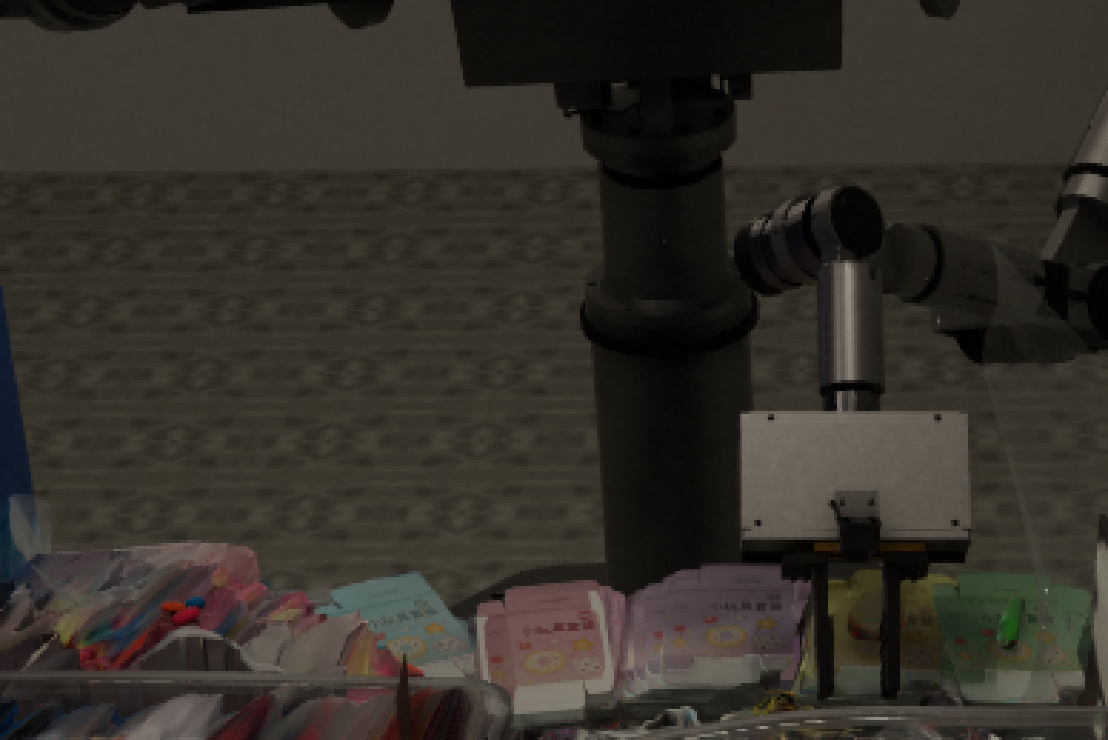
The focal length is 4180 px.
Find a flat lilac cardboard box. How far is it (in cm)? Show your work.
Pixel: (723, 638)
Opposite edges: (666, 622), (793, 622)
Apparent size = 793 - 666 = 127 px
Physical size ≈ 8.3 cm
Depth = focal length · physical size / apparent size = 4180 · 8.3 / 127 = 273.2 cm
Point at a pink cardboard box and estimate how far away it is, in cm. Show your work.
Pixel: (555, 661)
Opposite edges: (479, 656), (608, 640)
Apparent size = √((608 - 479)² + (656 - 640)²) = 130 px
Physical size ≈ 8.3 cm
Depth = focal length · physical size / apparent size = 4180 · 8.3 / 130 = 266.9 cm
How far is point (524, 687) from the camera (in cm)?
267.4
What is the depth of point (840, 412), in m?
2.604
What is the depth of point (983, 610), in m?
2.731
